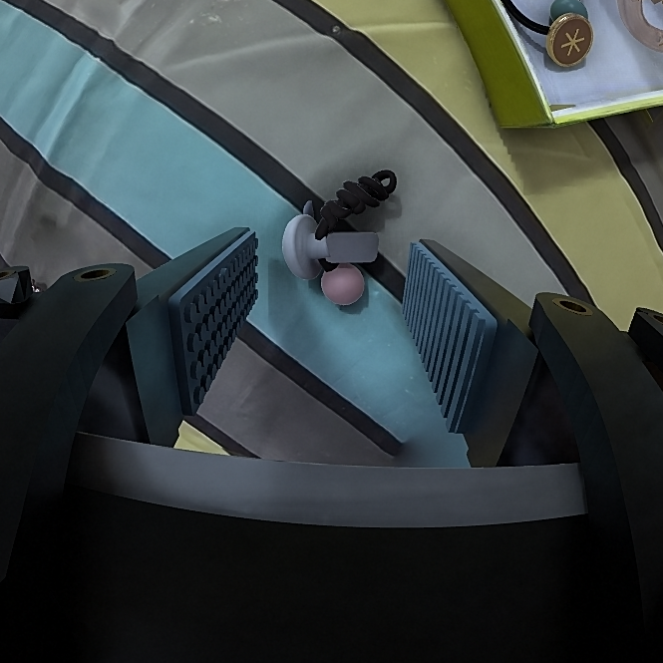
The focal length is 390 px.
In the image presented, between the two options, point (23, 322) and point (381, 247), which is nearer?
point (23, 322)

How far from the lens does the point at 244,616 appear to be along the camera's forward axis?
0.01 meters

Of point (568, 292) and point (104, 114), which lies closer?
point (104, 114)

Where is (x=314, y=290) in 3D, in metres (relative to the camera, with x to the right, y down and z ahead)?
(-0.006, -0.015, 0.140)

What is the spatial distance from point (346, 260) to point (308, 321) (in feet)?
0.11

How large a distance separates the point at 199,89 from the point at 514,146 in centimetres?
11.2

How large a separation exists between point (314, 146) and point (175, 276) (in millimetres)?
80

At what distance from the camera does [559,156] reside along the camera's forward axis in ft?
0.38

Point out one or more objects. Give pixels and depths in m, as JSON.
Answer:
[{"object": "black cord hair tie", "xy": [577, 31], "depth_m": 0.083}]

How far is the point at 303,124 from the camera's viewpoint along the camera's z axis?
0.12m

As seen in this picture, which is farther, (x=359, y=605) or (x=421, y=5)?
(x=421, y=5)

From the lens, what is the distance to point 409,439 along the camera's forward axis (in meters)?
0.17

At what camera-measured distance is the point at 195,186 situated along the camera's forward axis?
12.3cm

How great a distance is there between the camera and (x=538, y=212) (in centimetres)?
12.6

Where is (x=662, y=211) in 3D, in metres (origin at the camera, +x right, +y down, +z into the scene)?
(0.147, -0.054, 0.121)

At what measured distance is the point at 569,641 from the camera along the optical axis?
0.47 inches

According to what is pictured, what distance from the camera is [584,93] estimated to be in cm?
10.2

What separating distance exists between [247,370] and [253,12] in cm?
13.7
